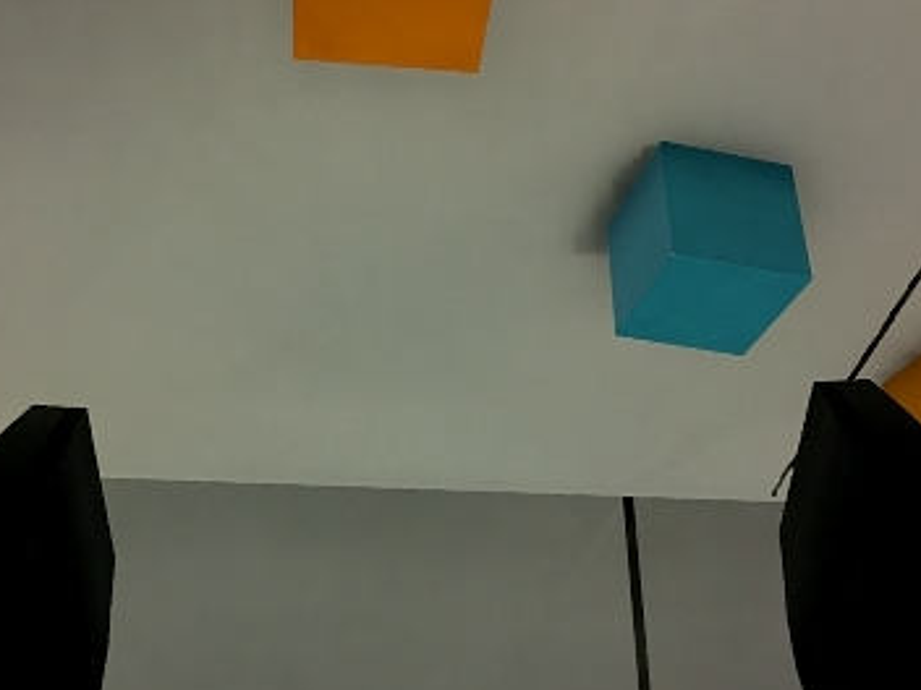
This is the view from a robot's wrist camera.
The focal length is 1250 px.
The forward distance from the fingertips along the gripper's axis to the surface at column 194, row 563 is 27.3 centimetres.
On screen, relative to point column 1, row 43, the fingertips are lower.
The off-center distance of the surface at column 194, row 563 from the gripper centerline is 8.9 centimetres to the left.
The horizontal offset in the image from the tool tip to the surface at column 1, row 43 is 10.7 centimetres to the left.
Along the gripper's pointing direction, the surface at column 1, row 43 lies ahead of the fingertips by 21.1 centimetres.
